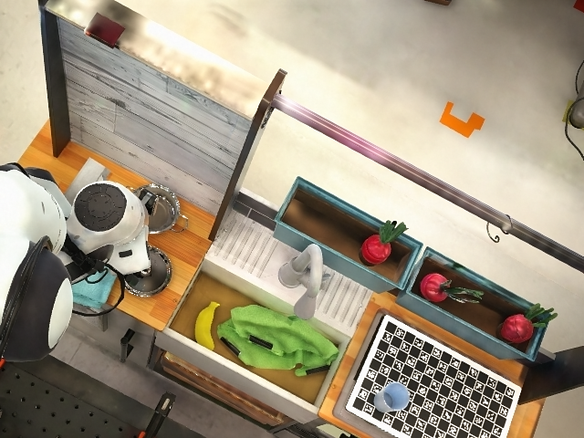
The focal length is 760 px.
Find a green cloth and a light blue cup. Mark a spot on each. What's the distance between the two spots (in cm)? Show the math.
Green cloth: at (264, 334), depth ~ 149.7 cm
Light blue cup: at (397, 391), depth ~ 136.3 cm
Difference in the image plane ~ 25.7 cm
Depth difference = 149.7 - 136.3 = 13.4 cm
Straight-line distance = sqrt(difference in the image plane**2 + depth difference**2) = sqrt(25.7**2 + 13.4**2) = 29.0 cm
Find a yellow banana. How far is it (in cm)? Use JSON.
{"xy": [205, 316], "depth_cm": 147.6}
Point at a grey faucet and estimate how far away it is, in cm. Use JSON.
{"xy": [315, 255], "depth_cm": 127.3}
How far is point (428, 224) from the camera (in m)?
2.23
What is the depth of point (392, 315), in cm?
148.8
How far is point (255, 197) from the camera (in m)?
1.41
